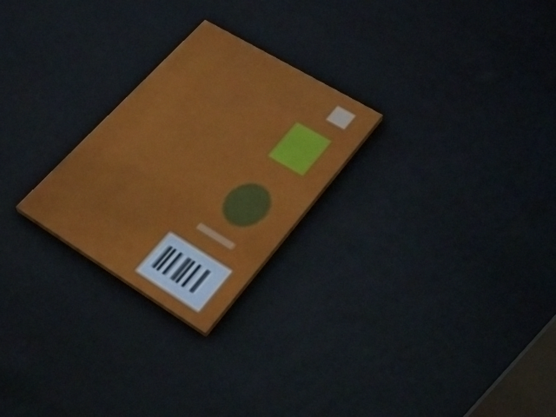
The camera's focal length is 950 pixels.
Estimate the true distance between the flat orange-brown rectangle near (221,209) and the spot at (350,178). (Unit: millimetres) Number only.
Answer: 88
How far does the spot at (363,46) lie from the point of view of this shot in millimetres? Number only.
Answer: 675
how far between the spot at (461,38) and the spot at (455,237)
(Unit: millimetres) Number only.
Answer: 167
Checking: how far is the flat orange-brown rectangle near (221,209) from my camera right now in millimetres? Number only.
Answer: 593
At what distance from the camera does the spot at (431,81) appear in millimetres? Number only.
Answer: 658
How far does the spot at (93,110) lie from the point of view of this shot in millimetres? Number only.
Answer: 643
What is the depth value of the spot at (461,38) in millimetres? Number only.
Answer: 680
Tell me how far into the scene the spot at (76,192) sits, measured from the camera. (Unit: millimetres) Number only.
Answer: 600
